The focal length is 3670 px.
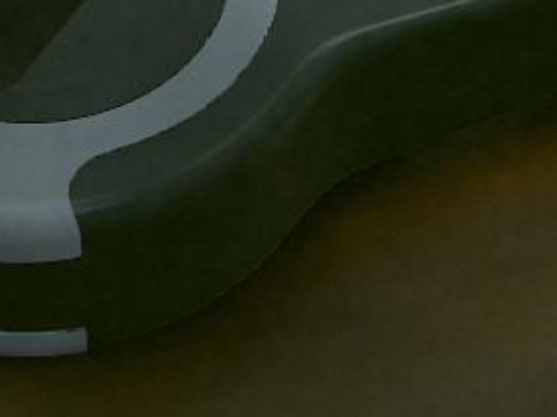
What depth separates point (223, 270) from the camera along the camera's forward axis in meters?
0.531

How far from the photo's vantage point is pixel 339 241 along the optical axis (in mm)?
549

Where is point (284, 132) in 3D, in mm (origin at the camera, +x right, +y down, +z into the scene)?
(1, -11, 520)

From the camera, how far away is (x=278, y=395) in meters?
0.533

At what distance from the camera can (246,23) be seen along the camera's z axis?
523 millimetres

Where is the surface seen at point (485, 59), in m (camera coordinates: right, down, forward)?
(0.030, -0.022, 0.542)

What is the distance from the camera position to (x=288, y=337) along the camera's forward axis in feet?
1.768

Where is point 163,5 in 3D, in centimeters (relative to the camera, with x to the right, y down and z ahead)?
(-1.6, -2.9, 52.4)

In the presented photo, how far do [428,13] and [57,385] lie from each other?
7.6 centimetres

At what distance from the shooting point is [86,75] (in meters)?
0.516

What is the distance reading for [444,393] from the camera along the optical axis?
533 millimetres

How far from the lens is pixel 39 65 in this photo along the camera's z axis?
517 millimetres

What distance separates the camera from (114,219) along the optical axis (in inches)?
19.97
